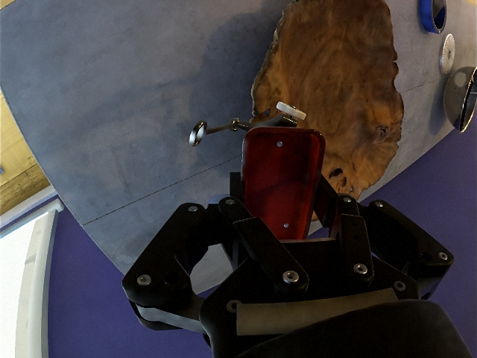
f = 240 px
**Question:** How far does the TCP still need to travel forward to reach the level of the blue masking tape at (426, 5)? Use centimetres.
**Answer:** about 19.6 centimetres

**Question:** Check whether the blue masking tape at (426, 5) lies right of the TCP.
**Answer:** yes

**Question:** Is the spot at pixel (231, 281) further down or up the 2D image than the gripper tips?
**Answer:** down

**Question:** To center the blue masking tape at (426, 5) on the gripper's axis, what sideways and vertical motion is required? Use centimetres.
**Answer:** right by 30.3 centimetres and up by 23.4 centimetres

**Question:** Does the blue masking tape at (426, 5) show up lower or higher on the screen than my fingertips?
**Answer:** higher

